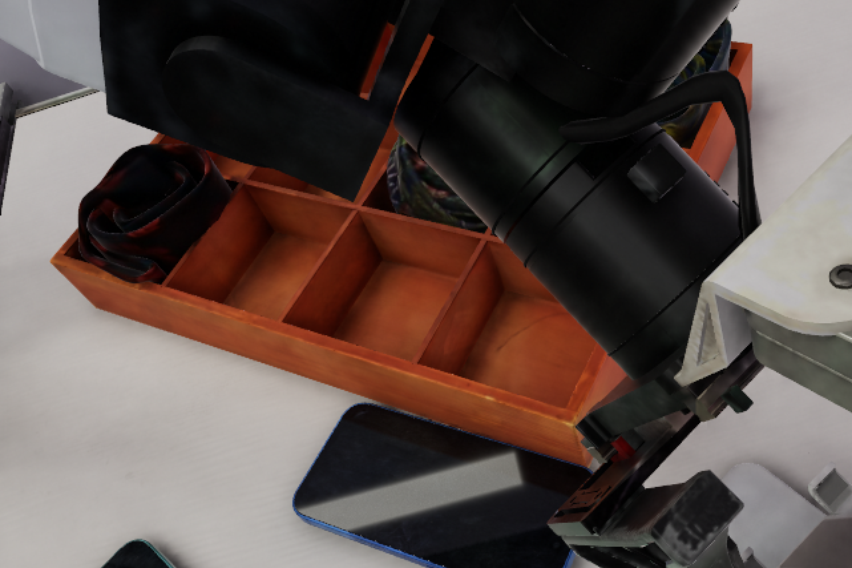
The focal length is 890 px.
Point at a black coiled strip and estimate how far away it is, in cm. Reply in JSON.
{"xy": [157, 189], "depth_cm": 54.7}
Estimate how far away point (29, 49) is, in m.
0.236
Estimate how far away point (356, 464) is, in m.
0.459
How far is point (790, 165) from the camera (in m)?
0.522
